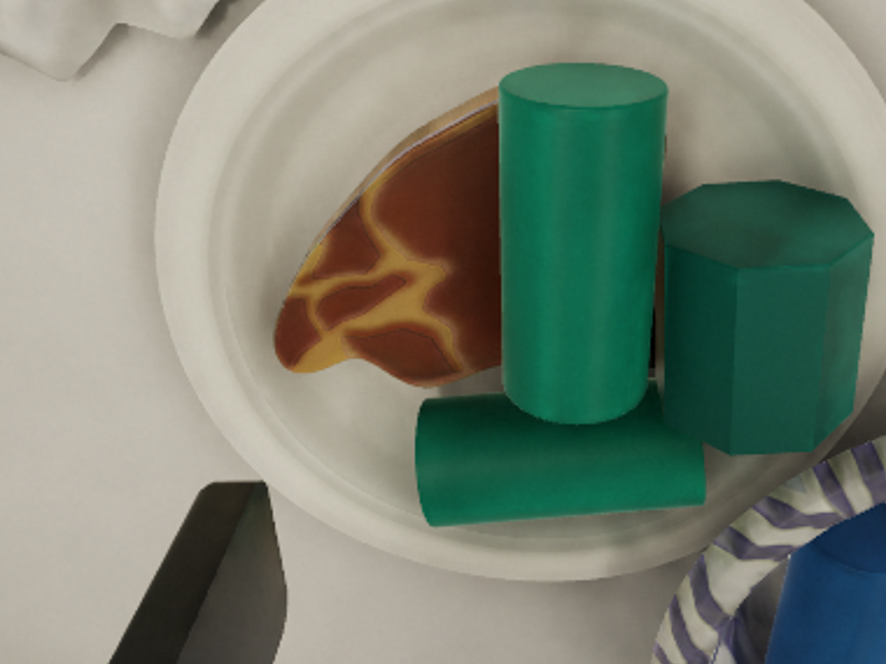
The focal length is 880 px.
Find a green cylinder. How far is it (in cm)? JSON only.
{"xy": [586, 215], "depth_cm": 14.0}
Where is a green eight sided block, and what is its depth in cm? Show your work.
Pixel: (740, 378)
Edge pixels: (764, 181), (764, 454)
Size in pixels = 454 - 181 = 273 px
Real size ~ 5.3 cm
Depth = focal length * real size / size in pixels = 880 * 5.3 / 273 = 17.1 cm
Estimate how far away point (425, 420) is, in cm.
18.6
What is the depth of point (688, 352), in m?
0.161
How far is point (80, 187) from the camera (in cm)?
18.4
